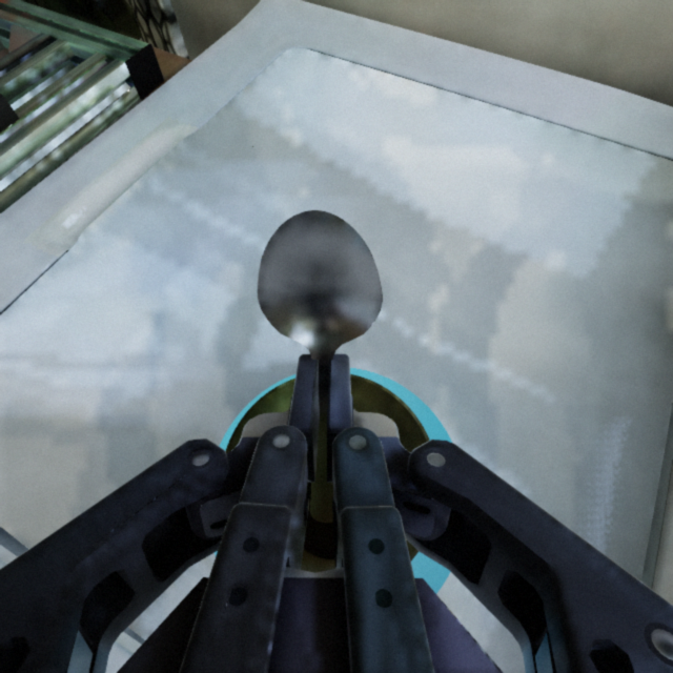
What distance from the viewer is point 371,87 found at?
0.433 m

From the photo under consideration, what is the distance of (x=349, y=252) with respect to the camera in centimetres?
10.9

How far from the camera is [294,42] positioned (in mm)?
480

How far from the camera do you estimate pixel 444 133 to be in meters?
0.394

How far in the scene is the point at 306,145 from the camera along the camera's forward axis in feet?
1.256

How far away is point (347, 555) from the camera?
2.94 inches

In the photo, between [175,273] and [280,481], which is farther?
[175,273]

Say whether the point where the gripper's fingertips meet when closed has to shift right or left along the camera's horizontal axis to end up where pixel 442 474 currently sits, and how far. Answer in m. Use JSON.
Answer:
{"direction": "right", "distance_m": 0.028}

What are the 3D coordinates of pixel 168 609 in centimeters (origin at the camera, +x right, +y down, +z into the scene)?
(-8.6, 14.1, 21.9)

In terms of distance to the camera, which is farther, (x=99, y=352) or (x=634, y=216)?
(x=634, y=216)

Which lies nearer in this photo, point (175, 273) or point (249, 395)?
point (249, 395)

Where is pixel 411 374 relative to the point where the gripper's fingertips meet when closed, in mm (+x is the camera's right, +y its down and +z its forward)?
(52, 10, 124)

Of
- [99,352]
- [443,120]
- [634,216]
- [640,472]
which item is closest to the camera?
[640,472]

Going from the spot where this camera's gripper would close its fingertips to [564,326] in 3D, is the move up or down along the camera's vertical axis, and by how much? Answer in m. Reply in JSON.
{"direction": "up", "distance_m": 0.021}

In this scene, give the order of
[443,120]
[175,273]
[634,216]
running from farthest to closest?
[443,120] > [634,216] > [175,273]

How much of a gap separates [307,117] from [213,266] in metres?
0.191

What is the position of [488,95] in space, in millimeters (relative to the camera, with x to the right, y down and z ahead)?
(154, -245, 433)

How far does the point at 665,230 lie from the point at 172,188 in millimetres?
406

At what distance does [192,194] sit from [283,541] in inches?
13.35

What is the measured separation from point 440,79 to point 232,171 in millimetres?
247

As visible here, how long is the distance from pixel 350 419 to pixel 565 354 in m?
0.224

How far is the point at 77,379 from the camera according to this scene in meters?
0.277

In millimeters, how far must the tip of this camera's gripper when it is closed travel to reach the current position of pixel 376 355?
134

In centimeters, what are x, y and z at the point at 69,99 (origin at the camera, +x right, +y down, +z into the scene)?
(-24.2, -21.5, 38.6)

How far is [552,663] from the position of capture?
72 mm

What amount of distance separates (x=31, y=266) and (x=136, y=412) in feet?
0.536

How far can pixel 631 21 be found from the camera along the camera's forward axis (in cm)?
43.8
